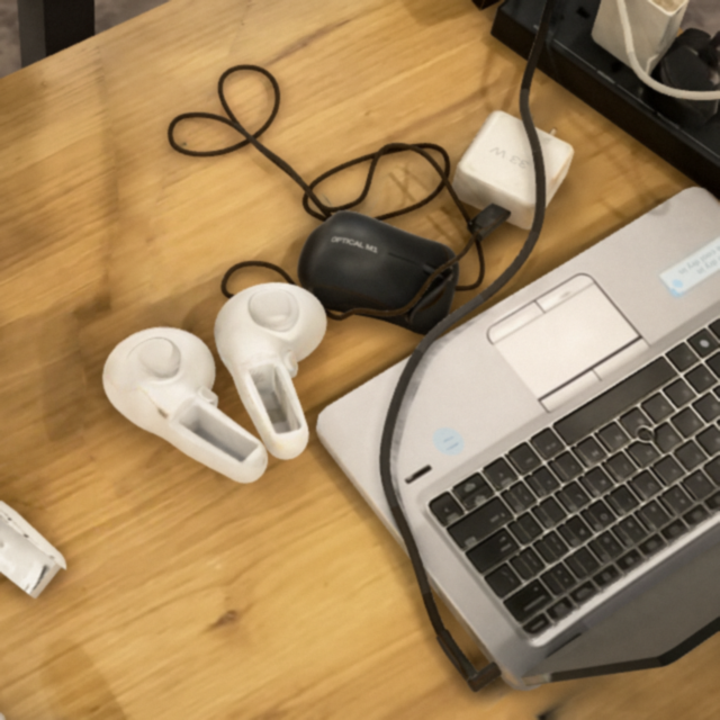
Q: If I'm looking through this camera, how far away is the white cables @ x=619, y=3? Use a full sentence.
A: Seen from the camera, the white cables @ x=619, y=3 lie at a depth of 1.3 m.
Q: Tell me the distance from the viewpoint to the black mouse cord @ x=323, y=208. Use a full sentence.
A: The estimated depth of the black mouse cord @ x=323, y=208 from the camera is 1.3 m.
Q: Find the real distance, not the image one, between the black mouse cord @ x=323, y=208 and the black laptop power plug @ x=459, y=656. Use a full sentence.
A: The black laptop power plug @ x=459, y=656 lies at a distance from the black mouse cord @ x=323, y=208 of about 0.3 m.
Q: If I'm looking through this camera, how far away is the white battery pack @ x=28, y=568? Use a full sentence.
A: The camera is separated from the white battery pack @ x=28, y=568 by 1.2 m.
Q: Need depth of the black laptop power plug @ x=459, y=656 from the camera. Use a full sentence.
A: The black laptop power plug @ x=459, y=656 sits 1.2 m from the camera.
Q: Range to the black usb plug @ x=488, y=218? Use a full sentence.
A: The distance from the camera to the black usb plug @ x=488, y=218 is 1.3 m.
Q: How far back from the lens is the spot at x=719, y=420? Use a full sentence.
A: The camera's distance to the spot at x=719, y=420 comes out to 1.3 m.
Q: Kindly provide the distance between the white battery pack @ x=28, y=568 and the black laptop power cord @ x=434, y=620. Use a full sentence.
A: The direct distance between the white battery pack @ x=28, y=568 and the black laptop power cord @ x=434, y=620 works out to 0.2 m.
